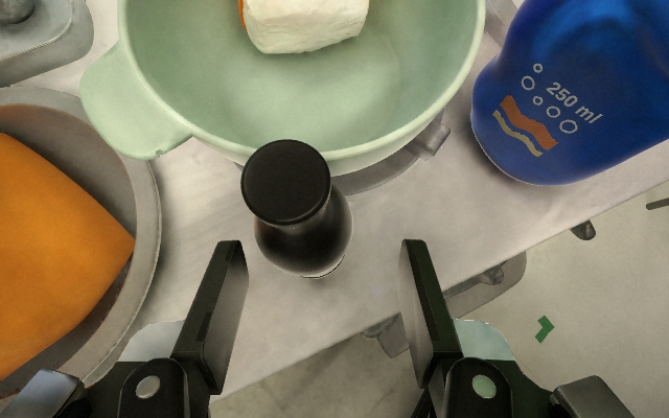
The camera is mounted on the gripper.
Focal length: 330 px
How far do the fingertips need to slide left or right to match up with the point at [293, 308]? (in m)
left 0.017m
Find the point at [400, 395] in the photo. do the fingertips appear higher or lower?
higher
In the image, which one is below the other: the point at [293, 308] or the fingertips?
the point at [293, 308]
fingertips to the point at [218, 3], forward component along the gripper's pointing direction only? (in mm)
94mm
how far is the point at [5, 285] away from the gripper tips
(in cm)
14.5cm
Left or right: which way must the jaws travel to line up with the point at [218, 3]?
left
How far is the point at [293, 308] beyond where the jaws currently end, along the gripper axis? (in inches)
0.7in
